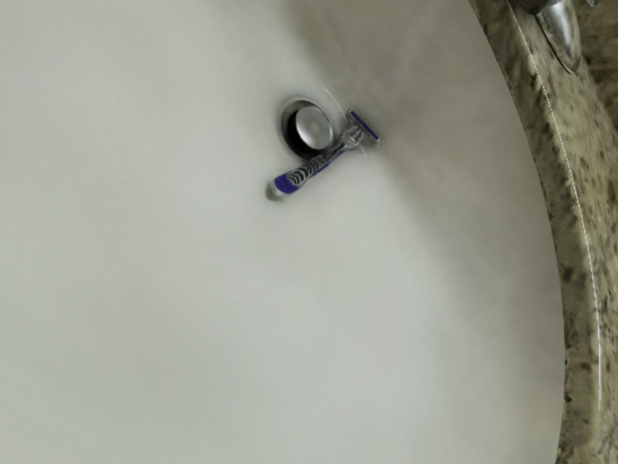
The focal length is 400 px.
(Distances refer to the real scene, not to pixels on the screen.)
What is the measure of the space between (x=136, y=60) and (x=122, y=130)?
0.048 metres

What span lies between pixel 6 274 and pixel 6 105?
0.077 m

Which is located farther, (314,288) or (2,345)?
(314,288)

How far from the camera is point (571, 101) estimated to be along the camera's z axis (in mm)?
286

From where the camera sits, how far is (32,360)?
15.5 centimetres

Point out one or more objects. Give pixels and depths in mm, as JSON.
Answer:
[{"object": "razor", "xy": [309, 169], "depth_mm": 305}, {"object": "sink drain stopper", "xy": [306, 135], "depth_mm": 318}]

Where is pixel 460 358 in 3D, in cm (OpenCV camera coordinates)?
(11.3, 9.4, 29.6)

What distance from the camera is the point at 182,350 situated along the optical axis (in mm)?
206

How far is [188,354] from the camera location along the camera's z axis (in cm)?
20.8

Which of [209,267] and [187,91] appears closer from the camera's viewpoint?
[209,267]

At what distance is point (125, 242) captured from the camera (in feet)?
0.676

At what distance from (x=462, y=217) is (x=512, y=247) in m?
0.046

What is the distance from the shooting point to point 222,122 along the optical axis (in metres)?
0.278

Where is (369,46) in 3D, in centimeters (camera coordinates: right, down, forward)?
(5.0, -15.1, 32.7)

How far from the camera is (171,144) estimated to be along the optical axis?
0.804ft

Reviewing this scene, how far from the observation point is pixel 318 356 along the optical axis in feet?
0.876

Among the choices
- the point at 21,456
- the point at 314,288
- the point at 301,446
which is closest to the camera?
the point at 21,456

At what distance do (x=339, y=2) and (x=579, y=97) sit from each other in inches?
7.77
